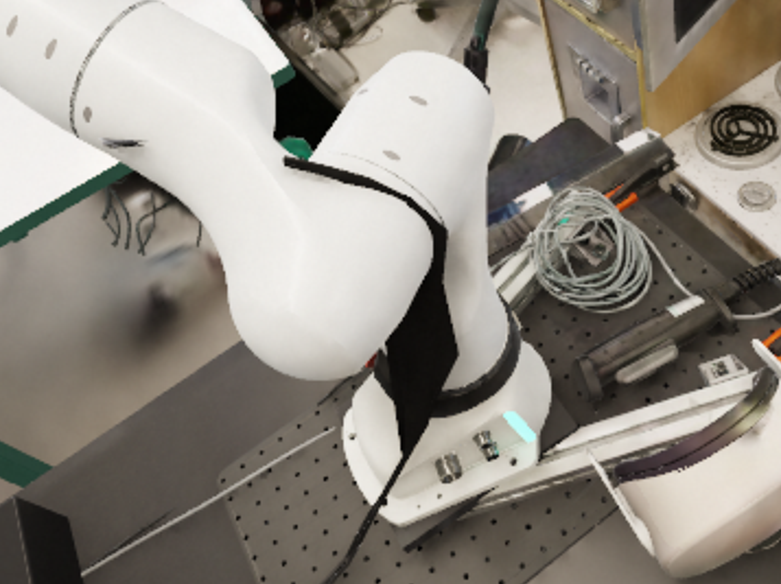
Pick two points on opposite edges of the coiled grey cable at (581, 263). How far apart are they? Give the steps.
Actual span ≈ 12.6 cm
Endpoints: (551, 293), (625, 220)
Span in pixels = √((625 − 551)² + (293 − 220)²) = 104 px
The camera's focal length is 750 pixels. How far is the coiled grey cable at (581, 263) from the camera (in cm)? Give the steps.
Depth = focal length × actual span ÷ span in pixels = 750 × 12.6 ÷ 104 = 90.9 cm
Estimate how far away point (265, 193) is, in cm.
45.3
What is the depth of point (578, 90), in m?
1.32
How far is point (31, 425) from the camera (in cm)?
183.3
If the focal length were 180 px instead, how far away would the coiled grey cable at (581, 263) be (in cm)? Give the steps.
Depth = focal length × actual span ÷ span in pixels = 180 × 12.6 ÷ 104 = 21.8 cm
